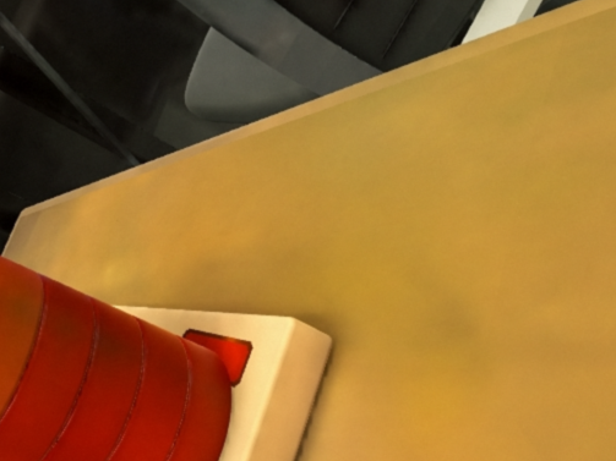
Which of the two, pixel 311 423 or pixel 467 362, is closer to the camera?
pixel 467 362

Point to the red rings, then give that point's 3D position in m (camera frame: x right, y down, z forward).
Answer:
(87, 456), at (-0.037, 0.038, 0.133)

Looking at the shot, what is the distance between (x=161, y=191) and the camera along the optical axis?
0.256 m

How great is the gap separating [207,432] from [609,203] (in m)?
0.078

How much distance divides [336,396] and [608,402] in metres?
0.054

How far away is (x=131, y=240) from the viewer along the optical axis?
25.7cm

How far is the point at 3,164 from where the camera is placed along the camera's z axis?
5.276 ft

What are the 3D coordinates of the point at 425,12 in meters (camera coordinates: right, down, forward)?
(0.095, -0.177, 0.659)

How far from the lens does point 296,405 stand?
5.84 inches

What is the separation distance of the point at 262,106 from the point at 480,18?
25.6 cm

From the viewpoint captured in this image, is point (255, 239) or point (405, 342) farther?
point (255, 239)

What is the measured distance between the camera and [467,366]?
128 millimetres

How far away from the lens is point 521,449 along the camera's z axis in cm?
11.4

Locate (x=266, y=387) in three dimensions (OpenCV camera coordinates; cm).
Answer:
(-0.8, 2.8, 14.5)

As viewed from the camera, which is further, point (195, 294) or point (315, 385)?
point (195, 294)

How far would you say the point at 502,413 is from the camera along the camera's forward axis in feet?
0.391

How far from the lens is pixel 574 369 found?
11.3 cm
